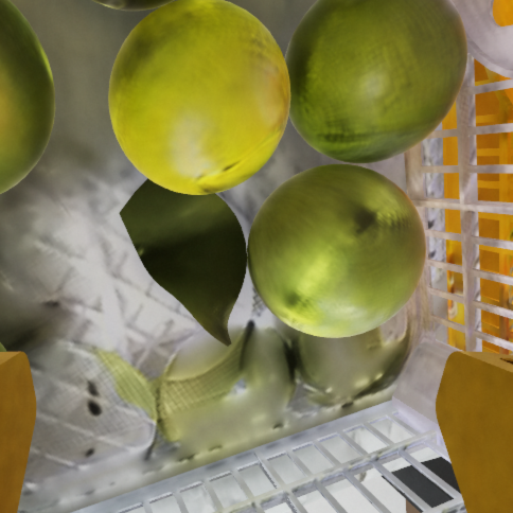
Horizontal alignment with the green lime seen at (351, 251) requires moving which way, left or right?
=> Right.
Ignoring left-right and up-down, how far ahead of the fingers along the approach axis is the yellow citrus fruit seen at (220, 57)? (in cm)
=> 7.2cm.
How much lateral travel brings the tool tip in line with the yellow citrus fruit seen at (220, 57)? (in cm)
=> Left: 0.1cm.
